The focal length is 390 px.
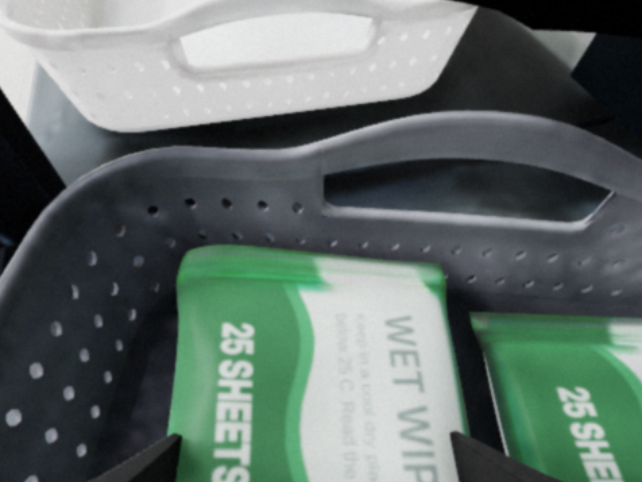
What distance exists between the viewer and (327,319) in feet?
0.394

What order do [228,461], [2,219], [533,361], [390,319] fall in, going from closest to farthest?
[228,461] < [390,319] < [533,361] < [2,219]

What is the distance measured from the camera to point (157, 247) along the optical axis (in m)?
0.147

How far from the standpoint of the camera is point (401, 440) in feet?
0.333

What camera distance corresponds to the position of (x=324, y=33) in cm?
29.7

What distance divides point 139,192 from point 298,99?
0.434 ft

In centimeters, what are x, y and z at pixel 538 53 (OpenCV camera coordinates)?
(15.9, -13.8, 30.1)

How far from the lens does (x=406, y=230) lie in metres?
0.149

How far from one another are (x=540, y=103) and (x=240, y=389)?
0.264 m

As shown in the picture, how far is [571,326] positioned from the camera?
0.518 feet

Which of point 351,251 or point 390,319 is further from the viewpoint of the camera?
point 351,251

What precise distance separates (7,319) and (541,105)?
29.9 centimetres

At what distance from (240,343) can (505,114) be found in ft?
0.328

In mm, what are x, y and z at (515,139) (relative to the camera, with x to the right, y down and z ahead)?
(57, -30, 120)

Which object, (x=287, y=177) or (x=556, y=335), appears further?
(x=556, y=335)

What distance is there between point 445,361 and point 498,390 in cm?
3.9

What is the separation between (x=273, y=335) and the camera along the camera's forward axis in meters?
0.115

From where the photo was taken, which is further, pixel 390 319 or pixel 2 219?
pixel 2 219

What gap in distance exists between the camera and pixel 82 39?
166 mm

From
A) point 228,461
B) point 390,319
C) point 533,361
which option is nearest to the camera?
point 228,461

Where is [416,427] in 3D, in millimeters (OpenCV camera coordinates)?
(24, 48, 104)

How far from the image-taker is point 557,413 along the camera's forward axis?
131mm

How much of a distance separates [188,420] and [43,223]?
6.8 cm
